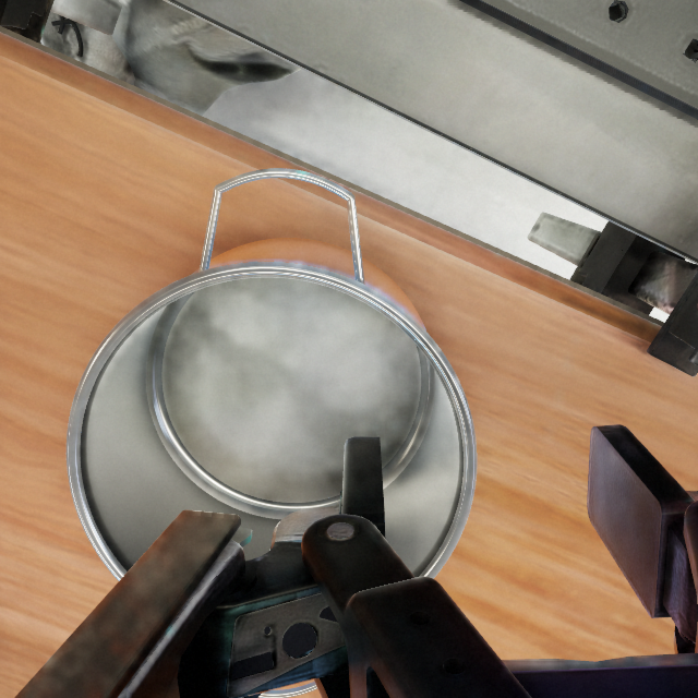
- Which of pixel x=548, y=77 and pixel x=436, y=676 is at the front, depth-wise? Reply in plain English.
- That's pixel x=436, y=676.
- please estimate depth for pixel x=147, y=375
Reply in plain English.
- Around 24.3 cm.
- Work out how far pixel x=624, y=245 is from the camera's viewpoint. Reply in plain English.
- The camera is 29.7 cm from pixel x=624, y=245.
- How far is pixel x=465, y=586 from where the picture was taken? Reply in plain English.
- 27.0 cm.
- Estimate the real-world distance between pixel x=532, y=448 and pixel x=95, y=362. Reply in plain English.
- That's roughly 14.4 cm.
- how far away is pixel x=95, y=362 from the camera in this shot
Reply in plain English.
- Somewhere near 17.6 cm.
